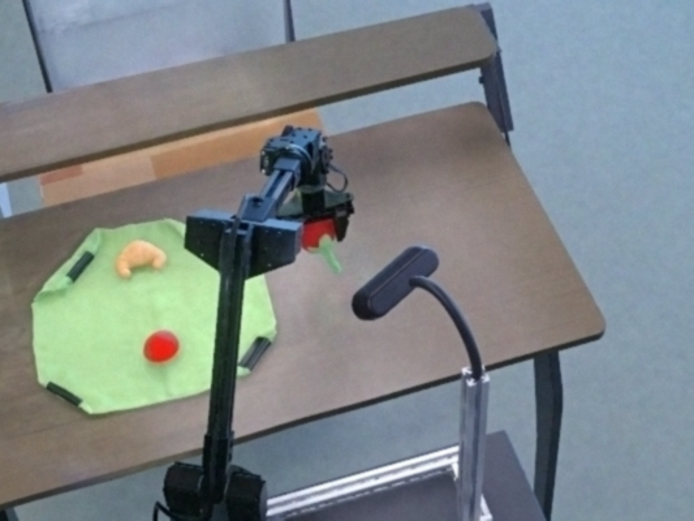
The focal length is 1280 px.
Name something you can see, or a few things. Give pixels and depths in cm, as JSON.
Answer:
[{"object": "red toy radish", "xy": [320, 235], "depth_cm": 158.7}, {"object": "toy croissant", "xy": [126, 261], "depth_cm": 165.8}]

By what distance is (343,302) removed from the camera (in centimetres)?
162.2

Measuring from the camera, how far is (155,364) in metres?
1.572

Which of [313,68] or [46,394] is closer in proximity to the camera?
[46,394]

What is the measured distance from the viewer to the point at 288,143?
4.688 ft

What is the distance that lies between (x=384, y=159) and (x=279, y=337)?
331 millimetres

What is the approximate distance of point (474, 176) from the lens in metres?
1.750

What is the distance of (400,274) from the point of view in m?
1.130

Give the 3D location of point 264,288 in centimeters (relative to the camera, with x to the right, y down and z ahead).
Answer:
(-10.5, 3.6, 164.0)

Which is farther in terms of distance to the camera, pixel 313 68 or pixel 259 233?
pixel 313 68

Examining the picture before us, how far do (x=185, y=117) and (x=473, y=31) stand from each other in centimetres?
41.0

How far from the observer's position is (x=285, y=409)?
1.524m

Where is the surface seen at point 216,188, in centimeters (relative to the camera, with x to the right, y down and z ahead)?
(-17.8, -9.9, 175.8)

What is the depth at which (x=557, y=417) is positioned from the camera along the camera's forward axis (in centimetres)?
181.7

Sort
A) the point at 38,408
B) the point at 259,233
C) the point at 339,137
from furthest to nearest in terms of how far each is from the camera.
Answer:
the point at 339,137
the point at 38,408
the point at 259,233

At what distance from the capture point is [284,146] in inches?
55.31

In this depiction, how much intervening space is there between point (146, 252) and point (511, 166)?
50.9cm

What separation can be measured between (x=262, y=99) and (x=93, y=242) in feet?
0.958
